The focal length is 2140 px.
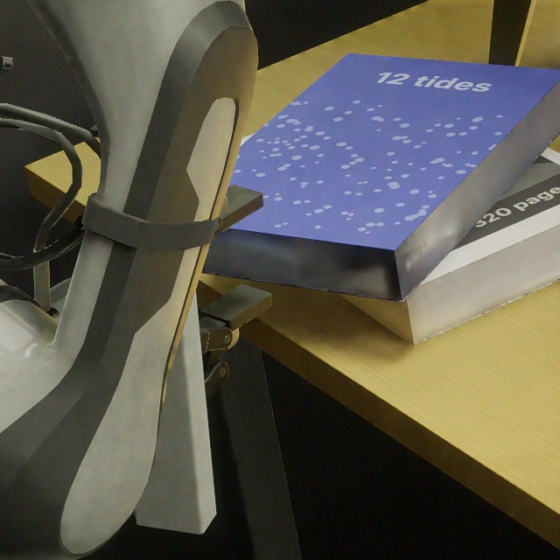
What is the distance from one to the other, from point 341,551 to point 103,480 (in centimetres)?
109.8

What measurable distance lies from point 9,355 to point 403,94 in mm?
549

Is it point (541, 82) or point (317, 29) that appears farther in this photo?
point (317, 29)

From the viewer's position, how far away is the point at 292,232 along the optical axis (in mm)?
1244

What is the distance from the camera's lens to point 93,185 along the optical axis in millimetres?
1516

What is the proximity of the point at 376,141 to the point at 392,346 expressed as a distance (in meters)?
0.147

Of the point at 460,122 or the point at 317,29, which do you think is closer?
the point at 460,122

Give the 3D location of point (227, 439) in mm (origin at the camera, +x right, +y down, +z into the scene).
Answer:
(-40, 121, 1625)

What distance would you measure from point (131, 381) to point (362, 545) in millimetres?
1121

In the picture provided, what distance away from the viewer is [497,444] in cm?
114.8

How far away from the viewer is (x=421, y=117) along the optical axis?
1.352 m

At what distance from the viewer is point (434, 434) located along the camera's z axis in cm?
116.9

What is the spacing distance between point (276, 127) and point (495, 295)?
19.9 centimetres

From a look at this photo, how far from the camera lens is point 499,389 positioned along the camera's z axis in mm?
1195

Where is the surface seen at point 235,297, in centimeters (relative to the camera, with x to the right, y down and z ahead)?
(-2.5, 1.0, 120.5)

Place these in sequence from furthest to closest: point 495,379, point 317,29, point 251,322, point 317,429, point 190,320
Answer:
point 317,429, point 317,29, point 251,322, point 495,379, point 190,320

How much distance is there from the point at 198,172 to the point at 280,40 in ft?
2.961

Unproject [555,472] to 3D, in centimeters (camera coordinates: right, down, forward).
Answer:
(14.4, 10.1, 111.7)

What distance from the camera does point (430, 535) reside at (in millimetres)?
2029

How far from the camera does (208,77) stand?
2.798 feet

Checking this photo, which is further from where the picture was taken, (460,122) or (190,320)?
(460,122)

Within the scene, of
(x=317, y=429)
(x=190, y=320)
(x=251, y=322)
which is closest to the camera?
(x=190, y=320)

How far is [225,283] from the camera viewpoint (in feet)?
4.451
